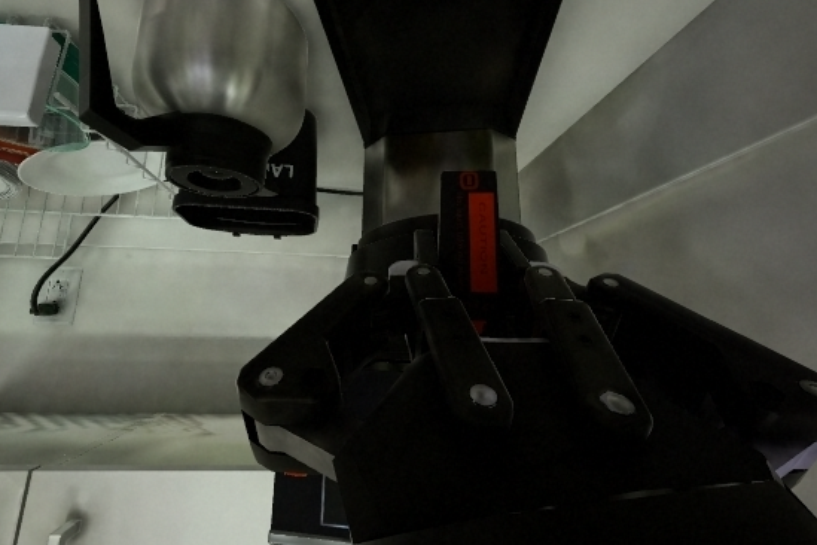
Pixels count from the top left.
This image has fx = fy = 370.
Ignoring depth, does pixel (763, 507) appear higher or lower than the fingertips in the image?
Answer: lower
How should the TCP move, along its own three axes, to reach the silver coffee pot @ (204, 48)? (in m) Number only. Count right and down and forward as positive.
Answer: [-0.189, -0.084, 0.184]
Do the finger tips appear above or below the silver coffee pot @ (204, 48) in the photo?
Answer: below
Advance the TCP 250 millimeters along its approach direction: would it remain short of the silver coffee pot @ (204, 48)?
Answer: no
